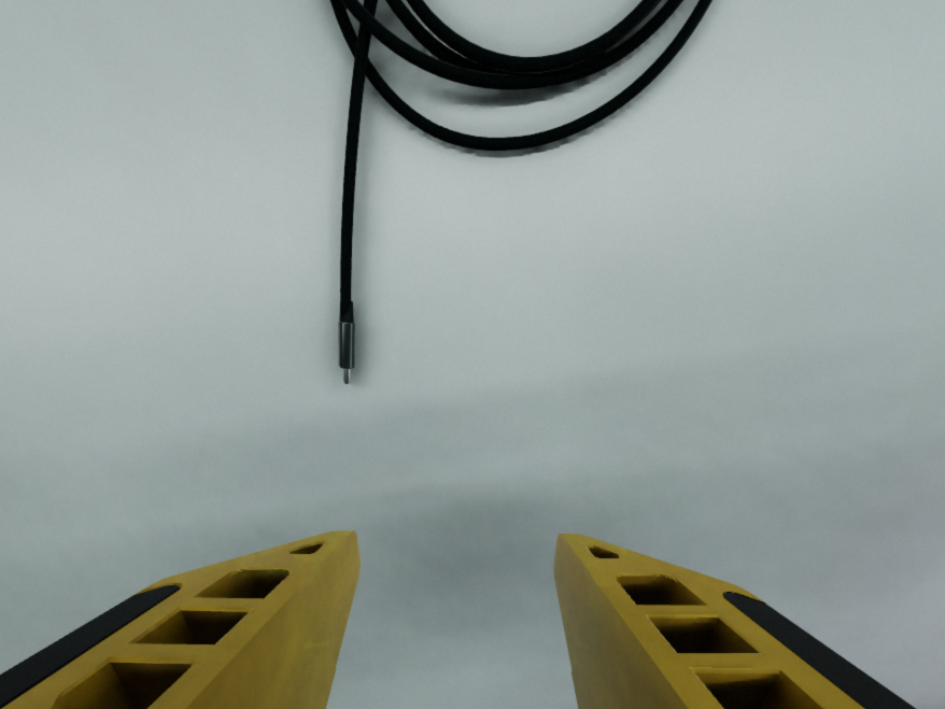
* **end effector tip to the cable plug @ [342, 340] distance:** 9.8 cm
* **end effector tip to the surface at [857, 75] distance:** 23.1 cm
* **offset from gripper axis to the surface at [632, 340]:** 7.6 cm to the right, 2.9 cm up
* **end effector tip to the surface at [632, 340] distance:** 12.3 cm
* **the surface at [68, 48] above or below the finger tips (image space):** above
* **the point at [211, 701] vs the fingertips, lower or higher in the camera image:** lower
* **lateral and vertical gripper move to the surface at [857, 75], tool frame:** 15.5 cm to the right, 12.8 cm up
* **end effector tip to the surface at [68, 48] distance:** 22.3 cm
